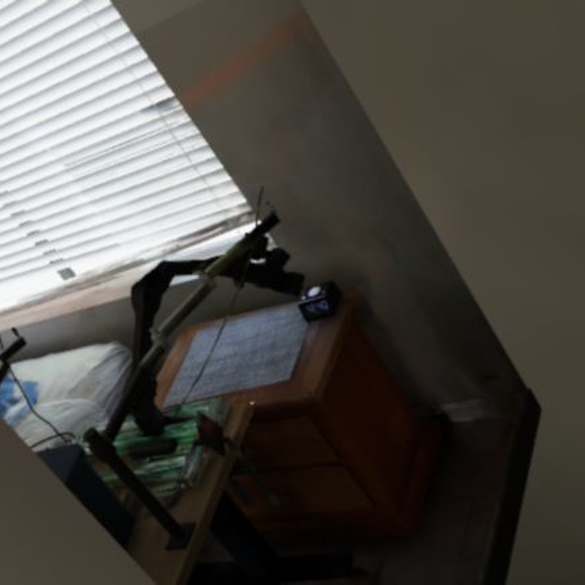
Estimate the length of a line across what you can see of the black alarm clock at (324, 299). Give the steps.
True size ~ 12.6 cm
Edge pixels: (299, 307), (342, 295)
Size in the image = sqrt((342 - 299)**2 + (307 - 295)**2) = 45 px
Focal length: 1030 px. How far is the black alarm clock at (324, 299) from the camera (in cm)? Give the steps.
Depth = focal length * true size / size in the image = 1030 * 12.6 / 45 = 288.4 cm
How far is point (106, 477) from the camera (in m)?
2.618
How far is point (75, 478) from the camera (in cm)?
230.6
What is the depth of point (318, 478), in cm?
289.9
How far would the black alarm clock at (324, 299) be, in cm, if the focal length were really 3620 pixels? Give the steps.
Depth = focal length * true size / size in the image = 3620 * 12.6 / 45 = 1013.6 cm
